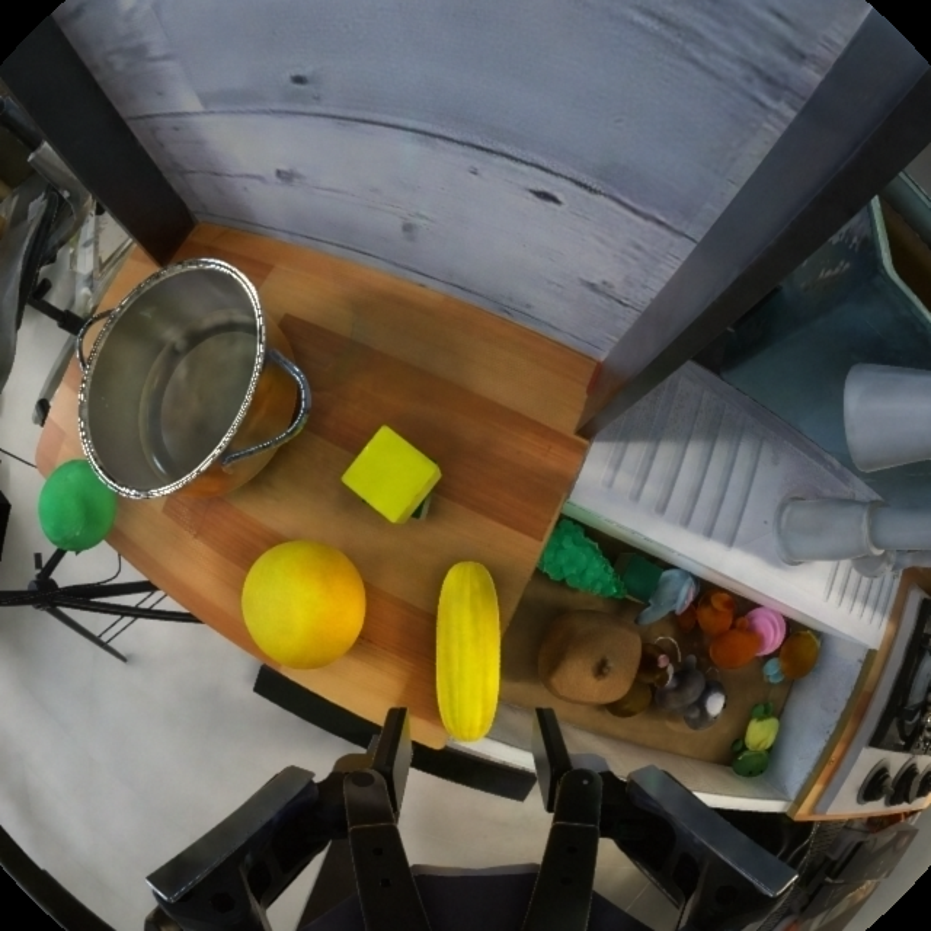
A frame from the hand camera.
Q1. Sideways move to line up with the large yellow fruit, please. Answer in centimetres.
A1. For the fingers to line up with the large yellow fruit, the hand should shift 7.8 centimeters to the left.

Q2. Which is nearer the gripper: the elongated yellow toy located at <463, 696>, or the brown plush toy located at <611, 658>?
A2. Measured against the elongated yellow toy located at <463, 696> and the brown plush toy located at <611, 658>, the gripper tips sit closer to the elongated yellow toy.

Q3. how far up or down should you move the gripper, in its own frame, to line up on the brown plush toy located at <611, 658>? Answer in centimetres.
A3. The TCP, moving up or down in the gripper's own frame to center on the brown plush toy located at <611, 658>, needs to go 2.9 centimeters down.

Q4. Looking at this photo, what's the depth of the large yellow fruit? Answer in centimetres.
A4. In camera coordinates, the large yellow fruit has a depth of 16.5 centimeters.

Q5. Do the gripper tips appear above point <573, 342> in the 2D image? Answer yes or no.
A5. No.

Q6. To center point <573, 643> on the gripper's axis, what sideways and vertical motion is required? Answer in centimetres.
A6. The sideways and vertical offset from the gripper's axis to point <573, 643> is 6.7 centimeters to the right and 1.7 centimeters down.

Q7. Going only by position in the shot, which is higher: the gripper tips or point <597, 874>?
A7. In the shot, the gripper tips appear higher than point <597, 874>.

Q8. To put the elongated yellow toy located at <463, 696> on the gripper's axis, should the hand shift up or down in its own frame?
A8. In gripper coordinates, pointing straight at the elongated yellow toy located at <463, 696> requires the gripper to move down.

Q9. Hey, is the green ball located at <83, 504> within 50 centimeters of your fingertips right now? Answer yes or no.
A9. yes

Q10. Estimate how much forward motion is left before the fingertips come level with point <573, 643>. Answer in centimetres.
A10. In the gripper's forward direction, the gap from the tips to point <573, 643> measures 10.8 centimeters.

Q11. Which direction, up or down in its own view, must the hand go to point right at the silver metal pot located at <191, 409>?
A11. Going by the hand-eye camera, the hand must shift toward the silver metal pot located at <191, 409> up.

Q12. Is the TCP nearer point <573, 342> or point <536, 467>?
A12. Among point <573, 342> and point <536, 467>, the end effector's fingertips are closer to point <536, 467>.

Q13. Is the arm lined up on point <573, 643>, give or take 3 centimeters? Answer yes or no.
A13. no

